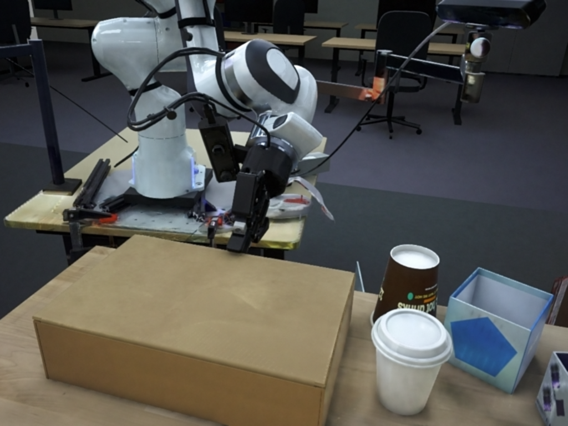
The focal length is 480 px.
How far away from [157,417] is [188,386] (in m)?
0.05

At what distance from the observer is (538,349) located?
0.62 m

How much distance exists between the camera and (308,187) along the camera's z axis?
114.5 cm

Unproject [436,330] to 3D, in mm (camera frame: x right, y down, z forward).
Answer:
(159, 123, 500)

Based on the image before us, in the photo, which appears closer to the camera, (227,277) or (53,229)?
(227,277)

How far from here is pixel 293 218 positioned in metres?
1.17

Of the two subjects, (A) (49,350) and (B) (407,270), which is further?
(B) (407,270)

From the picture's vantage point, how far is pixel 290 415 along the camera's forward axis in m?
0.47

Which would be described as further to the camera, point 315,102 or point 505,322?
point 315,102

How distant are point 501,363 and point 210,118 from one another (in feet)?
1.63

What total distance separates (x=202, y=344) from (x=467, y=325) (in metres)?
0.31

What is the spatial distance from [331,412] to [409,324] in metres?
0.13

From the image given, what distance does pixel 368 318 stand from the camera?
670mm

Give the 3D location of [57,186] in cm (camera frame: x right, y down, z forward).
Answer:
(-60.1, -7.1, 127.4)

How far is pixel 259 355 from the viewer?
0.47 metres

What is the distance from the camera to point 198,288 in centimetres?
57.7

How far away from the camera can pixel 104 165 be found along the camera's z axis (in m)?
1.36
